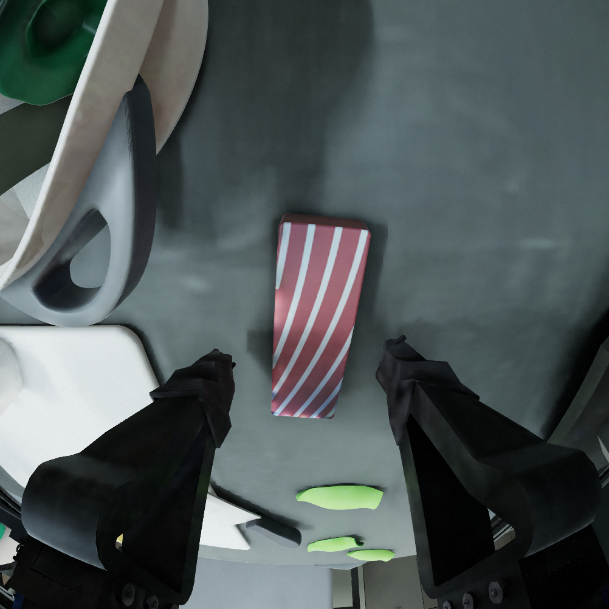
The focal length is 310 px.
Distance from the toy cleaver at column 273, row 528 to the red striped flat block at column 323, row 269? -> 0.207 metres
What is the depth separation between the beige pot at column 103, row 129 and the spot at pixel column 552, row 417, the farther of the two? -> 0.112 metres
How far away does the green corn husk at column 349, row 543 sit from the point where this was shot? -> 0.221 metres
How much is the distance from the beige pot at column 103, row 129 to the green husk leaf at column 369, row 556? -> 0.383 metres
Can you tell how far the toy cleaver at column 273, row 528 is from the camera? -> 0.188 metres
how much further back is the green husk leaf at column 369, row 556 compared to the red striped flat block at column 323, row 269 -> 0.166 metres
